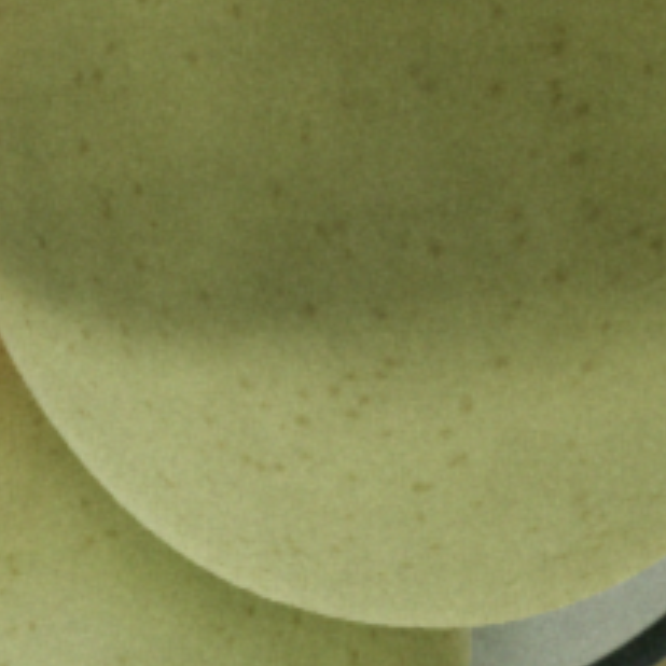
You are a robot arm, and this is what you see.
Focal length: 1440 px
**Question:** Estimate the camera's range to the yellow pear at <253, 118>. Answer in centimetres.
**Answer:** 7.8 centimeters

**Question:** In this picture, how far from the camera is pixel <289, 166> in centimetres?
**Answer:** 7.8 centimeters

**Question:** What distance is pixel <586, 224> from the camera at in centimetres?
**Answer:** 7.8 centimeters

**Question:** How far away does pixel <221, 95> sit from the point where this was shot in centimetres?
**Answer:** 7.8 centimeters

